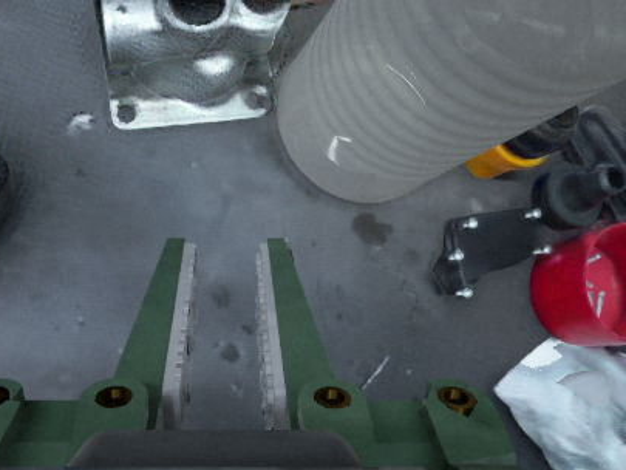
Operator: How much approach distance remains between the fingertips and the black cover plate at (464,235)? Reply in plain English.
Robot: To be level with the black cover plate at (464,235), the gripper must still advance 12.3cm.
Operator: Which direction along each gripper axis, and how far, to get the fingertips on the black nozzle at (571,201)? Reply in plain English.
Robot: The hand-frame displacement from the fingertips to the black nozzle at (571,201) is 15.6cm to the right, 2.3cm down and 12.9cm forward.
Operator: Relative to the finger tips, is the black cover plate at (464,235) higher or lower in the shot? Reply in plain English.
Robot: The black cover plate at (464,235) is higher in the shot.
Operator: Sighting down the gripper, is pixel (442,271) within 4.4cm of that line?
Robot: nope
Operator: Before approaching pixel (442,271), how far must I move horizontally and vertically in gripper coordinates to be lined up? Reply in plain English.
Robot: Aligning the claw with pixel (442,271) in the gripper's own frame takes 9.6cm to the right and 5.1cm down.
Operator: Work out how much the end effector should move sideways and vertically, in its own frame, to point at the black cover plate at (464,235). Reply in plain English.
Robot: To center the black cover plate at (464,235) on the tool axis, the gripper moves 10.8cm to the right and 3.8cm down.
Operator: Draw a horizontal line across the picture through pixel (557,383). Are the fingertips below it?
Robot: Nope.
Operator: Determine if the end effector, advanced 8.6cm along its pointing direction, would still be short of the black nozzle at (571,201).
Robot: yep
